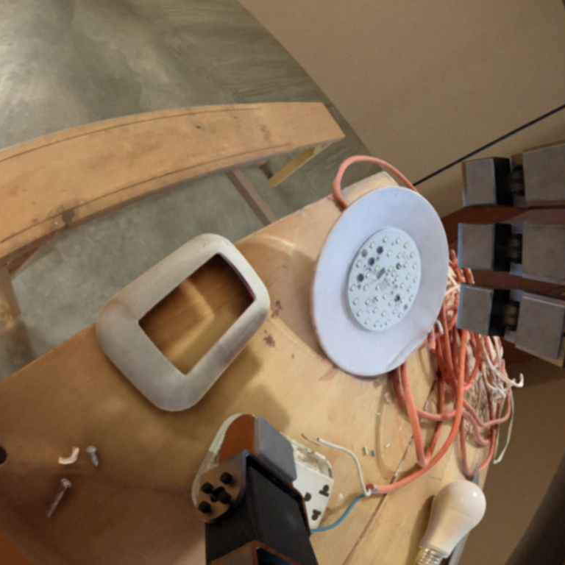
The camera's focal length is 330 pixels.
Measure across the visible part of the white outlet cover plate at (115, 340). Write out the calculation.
Real size ~ 6.4 cm
Edge pixels: (146, 272), (227, 366)
Size in the image = sqrt((227 - 146)**2 + (366 - 272)**2) = 124 px
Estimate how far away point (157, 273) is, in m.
0.156
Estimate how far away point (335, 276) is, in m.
0.227
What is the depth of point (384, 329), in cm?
26.5
